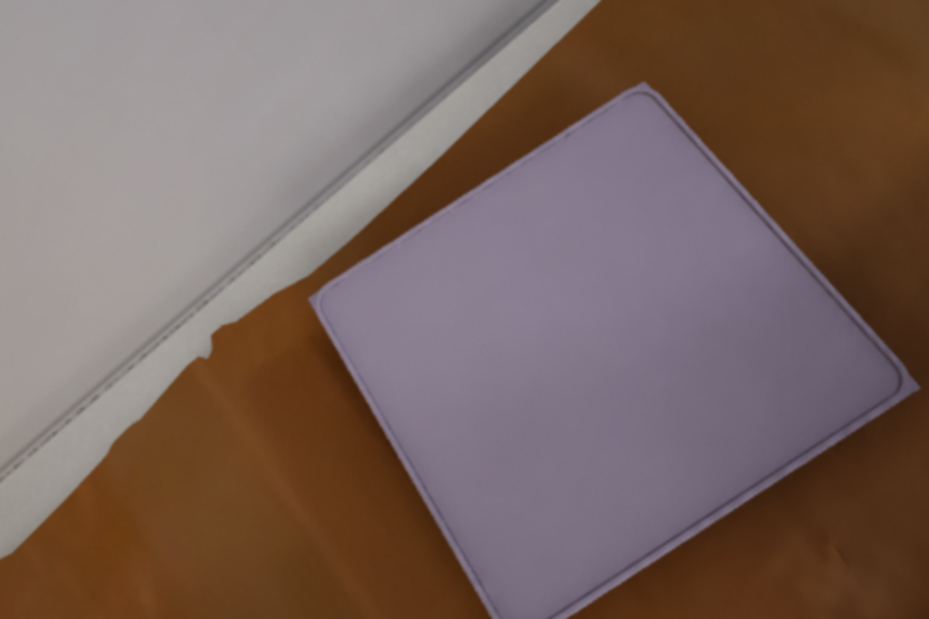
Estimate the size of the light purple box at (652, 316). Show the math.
Real size ≈ 15.3 cm
Opposite edges: (408, 475), (784, 231)
Size in the image = √((784 - 408)² + (475 - 231)²) = 448 px
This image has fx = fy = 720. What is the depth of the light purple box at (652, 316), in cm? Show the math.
Depth = focal length · real size / size in the image = 720 · 15.3 / 448 = 24.6 cm
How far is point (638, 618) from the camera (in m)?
0.27
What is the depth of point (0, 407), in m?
0.30
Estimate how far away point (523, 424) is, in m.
0.24
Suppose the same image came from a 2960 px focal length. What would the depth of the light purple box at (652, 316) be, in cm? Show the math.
Depth = focal length · real size / size in the image = 2960 · 15.3 / 448 = 101.1 cm
